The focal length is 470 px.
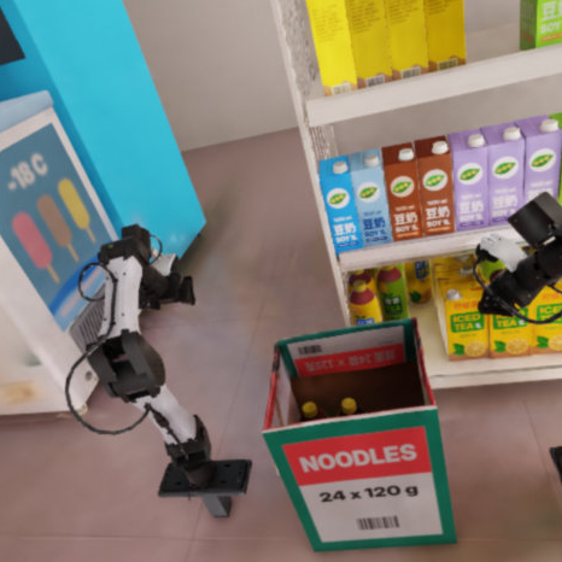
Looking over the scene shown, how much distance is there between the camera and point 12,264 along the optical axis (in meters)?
1.295

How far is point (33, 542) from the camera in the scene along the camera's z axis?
1.223 meters

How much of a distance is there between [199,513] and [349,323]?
0.595 m

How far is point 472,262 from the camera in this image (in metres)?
1.177

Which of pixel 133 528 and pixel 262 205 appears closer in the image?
pixel 133 528

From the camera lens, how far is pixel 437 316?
1.334m

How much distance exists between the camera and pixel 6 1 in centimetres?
139.5

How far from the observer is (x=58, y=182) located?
1.504 m

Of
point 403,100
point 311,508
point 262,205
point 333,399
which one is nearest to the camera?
point 403,100

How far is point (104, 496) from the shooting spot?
1282 mm

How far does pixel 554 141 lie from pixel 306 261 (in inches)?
48.35

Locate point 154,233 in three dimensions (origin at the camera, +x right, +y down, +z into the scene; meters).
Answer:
(-0.537, -0.205, 1.995)

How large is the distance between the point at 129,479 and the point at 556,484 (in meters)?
1.056

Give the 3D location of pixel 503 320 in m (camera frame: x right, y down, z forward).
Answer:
(0.519, 0.091, 1.086)

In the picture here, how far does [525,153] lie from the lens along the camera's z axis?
2.859 ft

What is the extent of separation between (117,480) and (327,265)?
108.3cm

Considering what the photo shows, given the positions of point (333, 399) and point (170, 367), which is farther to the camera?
point (170, 367)
